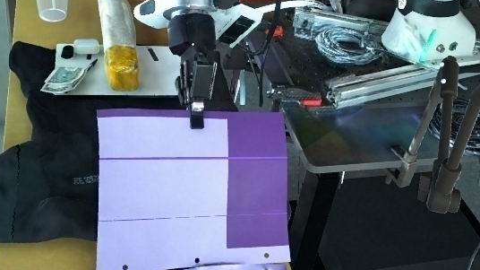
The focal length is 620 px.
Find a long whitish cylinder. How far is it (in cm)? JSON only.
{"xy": [127, 69], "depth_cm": 126.1}
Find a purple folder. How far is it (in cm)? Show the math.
Location: (210, 187)
Opposite edges: (98, 189), (287, 189)
Apparent size = 287 - 98 = 189 px
Actual size ~ 28.7 cm
Distance = focal length * actual size / apparent size = 620 * 28.7 / 189 = 94.1 cm
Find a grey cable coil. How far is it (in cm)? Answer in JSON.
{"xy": [338, 32], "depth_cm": 142.7}
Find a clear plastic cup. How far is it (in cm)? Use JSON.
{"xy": [55, 0], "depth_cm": 146.1}
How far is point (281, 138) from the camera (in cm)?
99.9
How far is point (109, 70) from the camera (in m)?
1.258
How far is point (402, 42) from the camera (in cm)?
132.4
